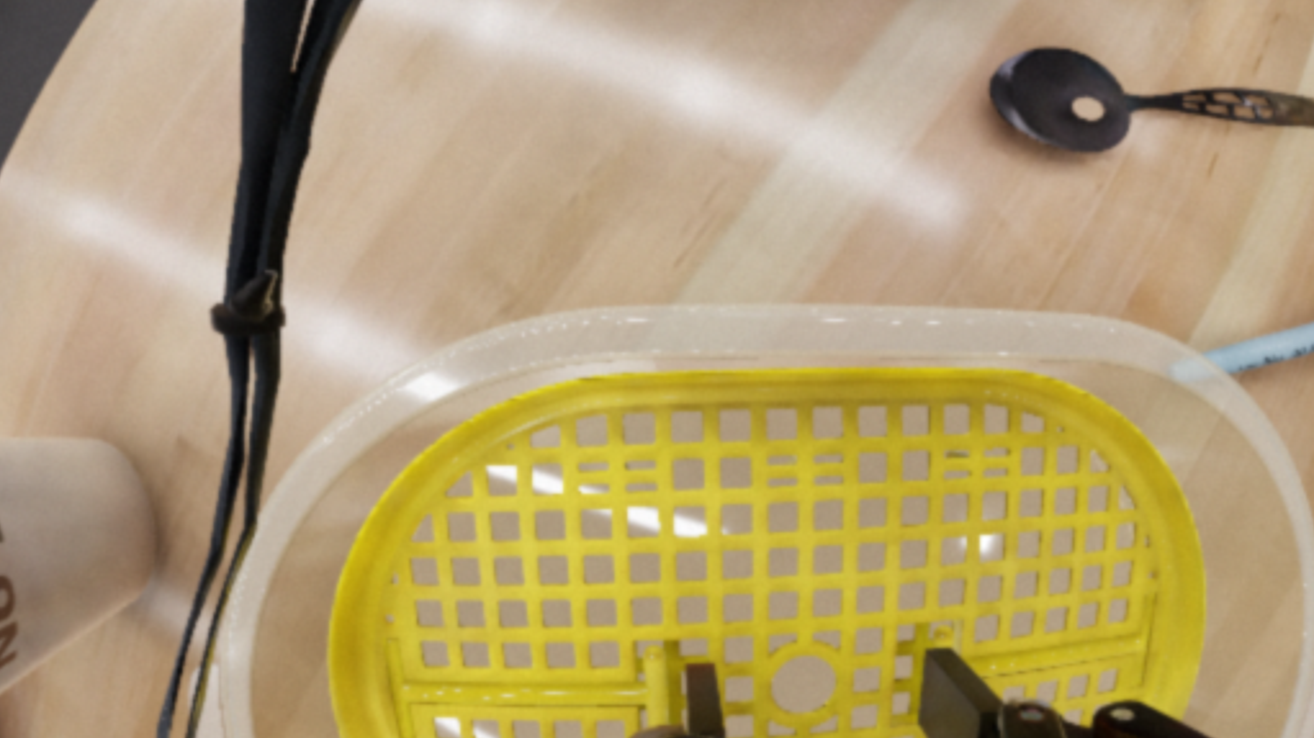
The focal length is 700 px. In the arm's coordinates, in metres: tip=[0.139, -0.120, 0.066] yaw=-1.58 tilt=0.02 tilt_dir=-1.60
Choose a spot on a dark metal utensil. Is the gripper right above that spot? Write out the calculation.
Dark metal utensil: at (1027, 104)
Spot straight below the gripper: (803, 658)
Offset right in the image: about 0.069 m
Offset up in the image: about 0.154 m
Image right, in the arm's axes = (cos(yaw), sin(yaw)) = (cos(-1.58), sin(-1.58)) = (-0.009, -1.000)
Image up, in the arm's axes = (-sin(yaw), cos(yaw)) = (1.000, -0.009)
Move = offset right * image right + offset up * image up = 0.069 * (-0.009, -1.000) + 0.154 * (1.000, -0.009) = (0.153, -0.070) m
Target = tip + move = (0.139, -0.120) + (0.153, -0.070) = (0.292, -0.190) m
Length of the move = sqrt(0.153^2 + (-0.070)^2) = 0.168 m
Lined up (within 0.02 m)? 0.168 >= 0.02, so no
